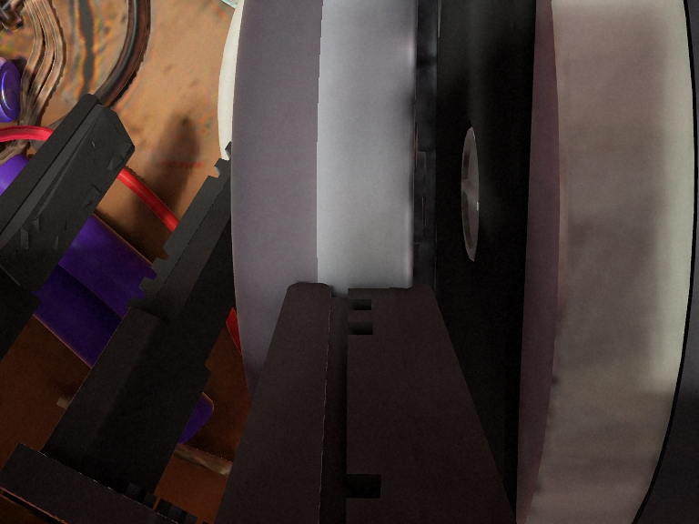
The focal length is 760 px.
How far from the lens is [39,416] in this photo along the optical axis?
0.239 meters

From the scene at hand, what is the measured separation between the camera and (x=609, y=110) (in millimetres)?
63

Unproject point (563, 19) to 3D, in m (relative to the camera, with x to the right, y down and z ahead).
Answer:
(0.018, -0.021, 0.065)

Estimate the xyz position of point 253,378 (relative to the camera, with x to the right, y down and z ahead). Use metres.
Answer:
(-0.010, 0.012, 0.077)

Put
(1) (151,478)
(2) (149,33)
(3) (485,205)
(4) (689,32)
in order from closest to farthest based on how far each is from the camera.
(3) (485,205) → (1) (151,478) → (4) (689,32) → (2) (149,33)

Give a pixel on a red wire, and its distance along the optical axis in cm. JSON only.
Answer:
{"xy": [150, 200], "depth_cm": 21.1}

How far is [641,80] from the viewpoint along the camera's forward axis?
0.064 metres

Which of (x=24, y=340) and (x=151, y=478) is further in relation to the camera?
(x=24, y=340)

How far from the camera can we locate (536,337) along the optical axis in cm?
7.7

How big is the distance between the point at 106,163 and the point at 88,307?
70 mm

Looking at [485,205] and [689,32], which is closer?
[485,205]

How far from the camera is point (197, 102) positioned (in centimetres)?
20.7

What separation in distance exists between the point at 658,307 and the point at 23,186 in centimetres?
12.0

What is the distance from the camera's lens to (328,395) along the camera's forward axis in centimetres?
5.2

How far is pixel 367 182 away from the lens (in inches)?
2.58

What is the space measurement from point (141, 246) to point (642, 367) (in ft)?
0.579

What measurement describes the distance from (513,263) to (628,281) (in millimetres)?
19

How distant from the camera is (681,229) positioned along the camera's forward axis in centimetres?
6.4
